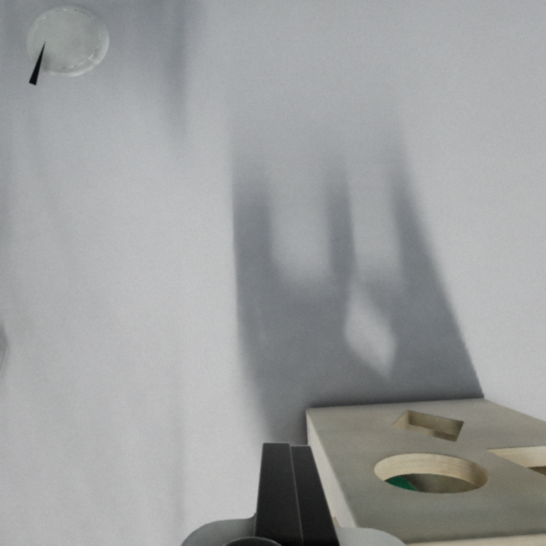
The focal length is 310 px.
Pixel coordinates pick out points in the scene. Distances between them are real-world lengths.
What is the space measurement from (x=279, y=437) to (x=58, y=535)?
169mm

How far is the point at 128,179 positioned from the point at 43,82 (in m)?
0.12

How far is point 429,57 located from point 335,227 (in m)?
0.18

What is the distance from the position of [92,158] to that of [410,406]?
1.051 feet

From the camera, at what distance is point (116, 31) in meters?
0.27

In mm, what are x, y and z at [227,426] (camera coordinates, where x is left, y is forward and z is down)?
(34, 230, 116)

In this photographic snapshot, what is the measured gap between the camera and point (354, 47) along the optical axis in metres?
0.28

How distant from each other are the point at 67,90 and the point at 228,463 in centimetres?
33.4

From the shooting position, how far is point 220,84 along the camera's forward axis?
269 millimetres

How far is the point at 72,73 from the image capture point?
0.870 feet

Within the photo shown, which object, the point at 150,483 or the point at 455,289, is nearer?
the point at 150,483

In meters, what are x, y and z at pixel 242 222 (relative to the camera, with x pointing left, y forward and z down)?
(0.025, 0.252, -0.041)

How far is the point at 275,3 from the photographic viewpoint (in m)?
0.28

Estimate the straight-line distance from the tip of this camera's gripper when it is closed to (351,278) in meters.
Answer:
0.19

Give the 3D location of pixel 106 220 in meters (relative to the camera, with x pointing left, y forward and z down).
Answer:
(0.135, 0.250, -0.043)

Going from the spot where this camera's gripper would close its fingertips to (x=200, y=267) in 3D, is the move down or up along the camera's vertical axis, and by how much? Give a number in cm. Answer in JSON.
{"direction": "up", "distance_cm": 5.8}

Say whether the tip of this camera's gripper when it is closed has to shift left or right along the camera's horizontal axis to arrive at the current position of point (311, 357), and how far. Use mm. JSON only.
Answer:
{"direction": "right", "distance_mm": 27}

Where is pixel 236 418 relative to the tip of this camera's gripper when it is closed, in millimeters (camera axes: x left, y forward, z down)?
(31, 152, 56)

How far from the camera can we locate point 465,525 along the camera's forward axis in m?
0.10

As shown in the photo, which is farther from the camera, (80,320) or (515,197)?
(515,197)

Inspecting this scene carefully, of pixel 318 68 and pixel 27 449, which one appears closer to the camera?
pixel 27 449

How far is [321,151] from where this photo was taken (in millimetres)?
263

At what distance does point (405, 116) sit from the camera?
0.882ft

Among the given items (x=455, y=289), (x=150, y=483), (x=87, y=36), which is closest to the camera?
(x=150, y=483)

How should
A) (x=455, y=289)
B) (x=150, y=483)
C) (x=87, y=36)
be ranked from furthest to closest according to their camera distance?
(x=87, y=36) > (x=455, y=289) > (x=150, y=483)

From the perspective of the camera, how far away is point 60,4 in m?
0.28
